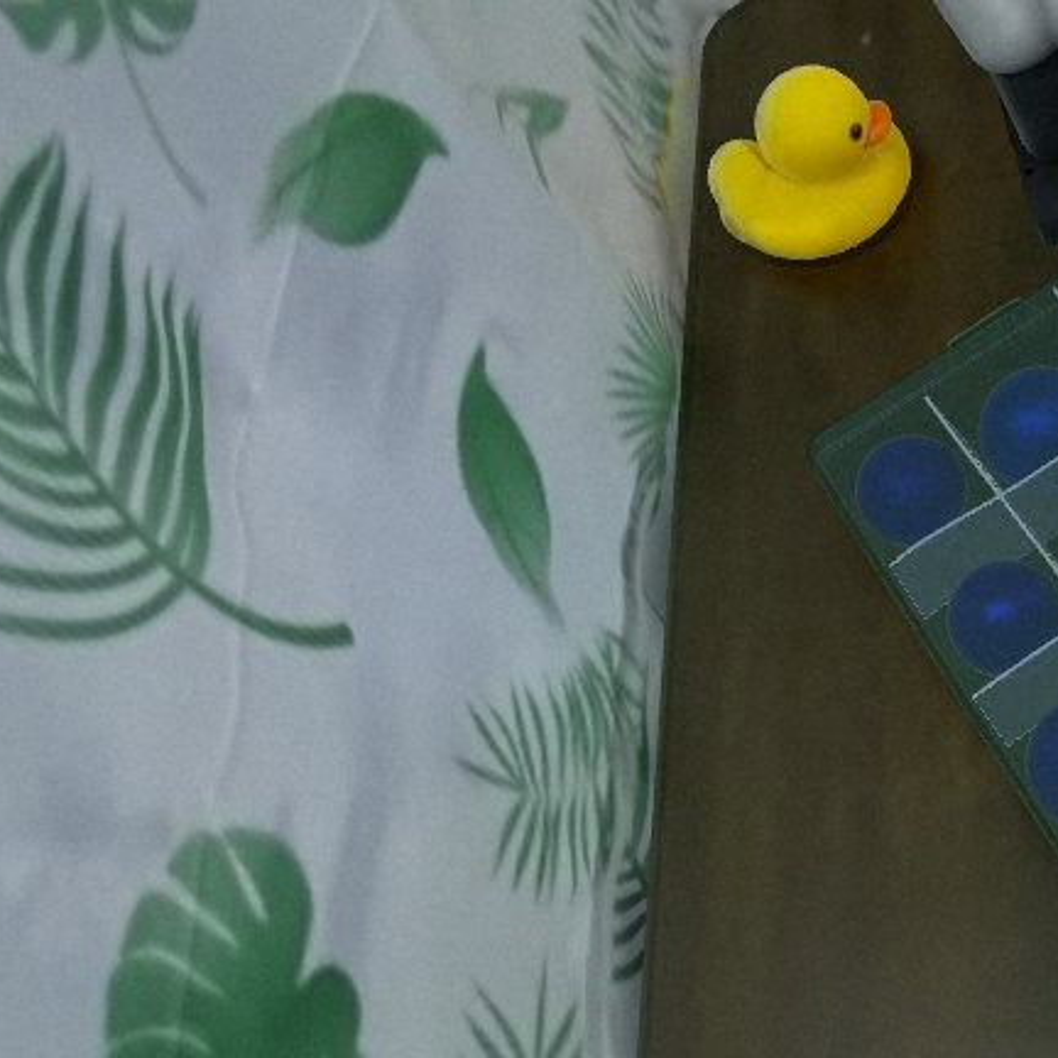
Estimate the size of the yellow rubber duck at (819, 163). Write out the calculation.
True size ~ 9.1 cm
Edge pixels: (754, 247), (869, 100)
Apparent size = sqrt((869 - 754)**2 + (247 - 100)**2) = 187 px
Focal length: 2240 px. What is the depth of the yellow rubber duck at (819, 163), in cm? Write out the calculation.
Distance = focal length * true size / apparent size = 2240 * 9.1 / 187 = 109.0 cm
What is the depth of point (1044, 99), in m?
0.83
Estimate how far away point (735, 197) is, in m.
1.09
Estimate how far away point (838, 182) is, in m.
1.08
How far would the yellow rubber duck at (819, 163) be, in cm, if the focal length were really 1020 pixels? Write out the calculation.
Distance = focal length * true size / apparent size = 1020 * 9.1 / 187 = 49.6 cm
